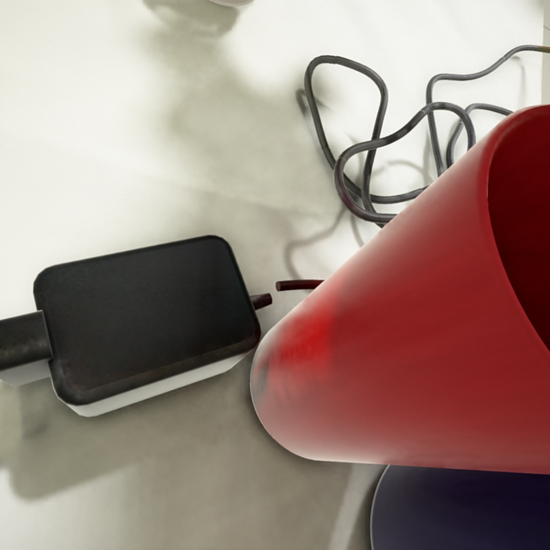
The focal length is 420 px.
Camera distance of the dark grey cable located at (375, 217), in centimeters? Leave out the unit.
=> 17.8
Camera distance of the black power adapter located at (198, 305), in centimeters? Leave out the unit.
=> 13.4
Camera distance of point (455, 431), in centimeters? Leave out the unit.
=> 7.2
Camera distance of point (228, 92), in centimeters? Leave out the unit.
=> 23.2
